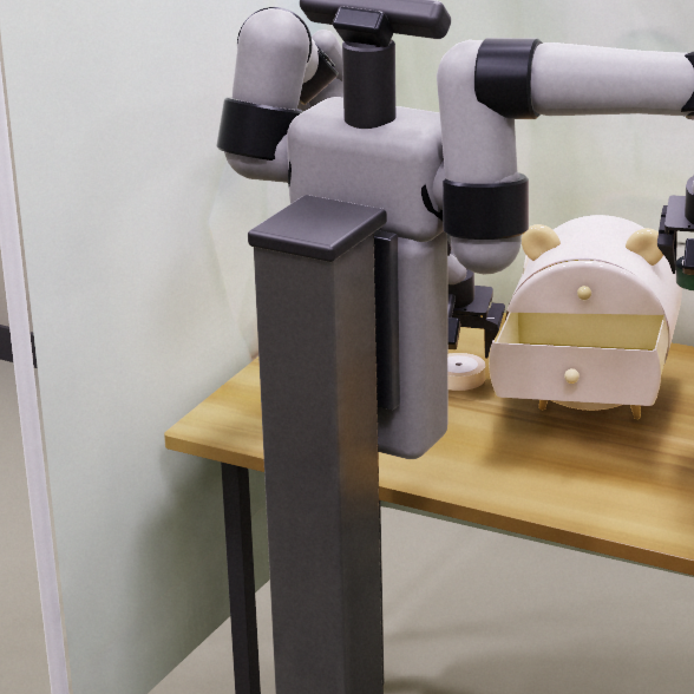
In this photo, of the surface at (531, 47) and the white drawer cabinet at (591, 341), the more distant one is the white drawer cabinet at (591, 341).
The nearer to the camera, of the surface at (611, 458) and the surface at (615, 587), is the surface at (611, 458).
Between the surface at (480, 423) and the surface at (372, 576), the nearer to the camera turns out to be the surface at (372, 576).
The surface at (542, 60) lies at roughly 2.05 meters from the camera.
Looking through the camera, the surface at (419, 306) is about 2.21 meters away.
